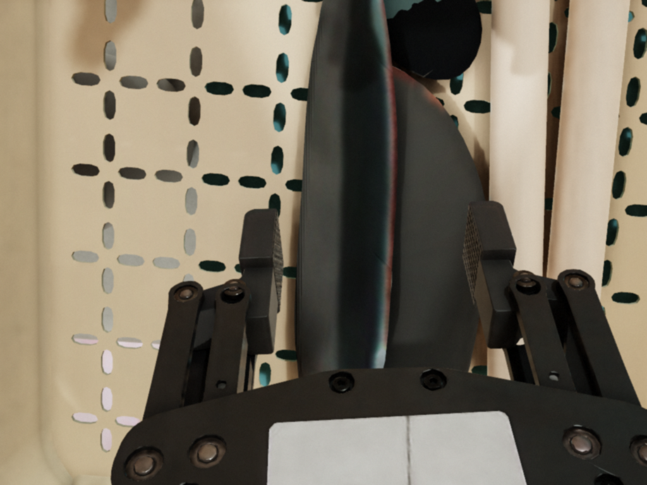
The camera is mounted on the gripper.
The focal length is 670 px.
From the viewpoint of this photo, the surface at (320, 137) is 225 mm away.
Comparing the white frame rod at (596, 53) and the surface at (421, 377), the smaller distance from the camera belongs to the surface at (421, 377).
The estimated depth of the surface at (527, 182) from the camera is 226 mm.
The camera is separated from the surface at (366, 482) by 103 mm.
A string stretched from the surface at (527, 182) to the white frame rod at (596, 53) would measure 46 mm.
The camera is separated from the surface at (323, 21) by 225 mm.
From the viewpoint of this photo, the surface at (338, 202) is 225 mm away.
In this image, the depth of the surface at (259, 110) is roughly 243 mm.
